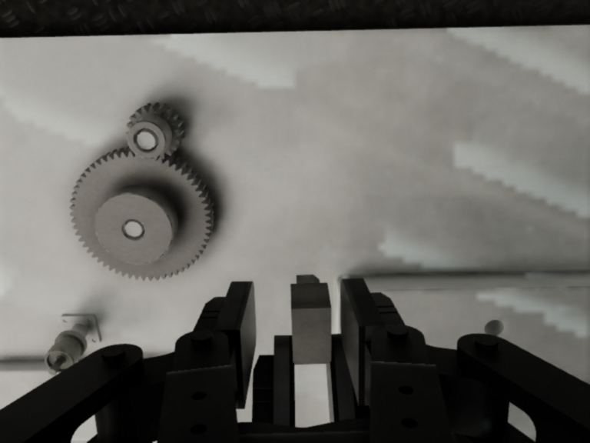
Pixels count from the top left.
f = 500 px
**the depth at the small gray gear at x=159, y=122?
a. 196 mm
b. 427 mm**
a.

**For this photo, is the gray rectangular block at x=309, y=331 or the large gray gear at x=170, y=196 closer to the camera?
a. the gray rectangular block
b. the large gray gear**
a.

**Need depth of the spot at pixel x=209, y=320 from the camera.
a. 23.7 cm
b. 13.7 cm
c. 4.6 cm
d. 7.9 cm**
b.

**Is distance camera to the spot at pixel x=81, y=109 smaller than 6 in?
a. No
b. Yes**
a.

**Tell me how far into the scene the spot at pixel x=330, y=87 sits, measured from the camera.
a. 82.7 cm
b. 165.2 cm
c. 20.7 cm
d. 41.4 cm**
c.

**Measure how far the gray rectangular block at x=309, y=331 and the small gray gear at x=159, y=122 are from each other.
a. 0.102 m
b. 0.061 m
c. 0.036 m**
a.

